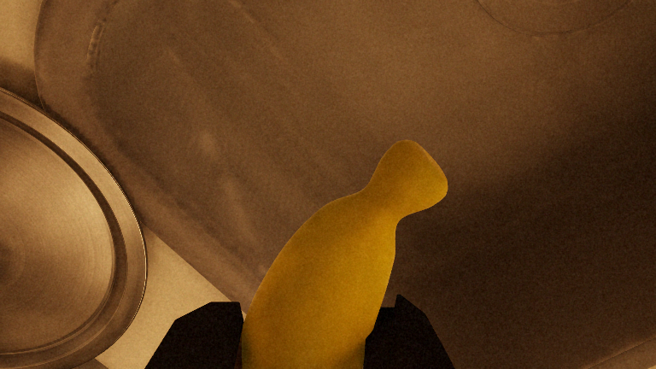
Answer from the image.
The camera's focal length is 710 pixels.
(1) Of the point at 629,289 and the point at 407,173, is the latter farther from the camera?
Solution: No
(2) In this photo, does the yellow banana at 340,290 lie less than 80mm from the point the shot was taken from?
Solution: No
(3) Is the point at 296,357 nearer than 200mm to the camera or not?
Solution: Yes
(4) Quick one: depth of the point at 313,342, in mm? Leave out the unit.
Solution: 108
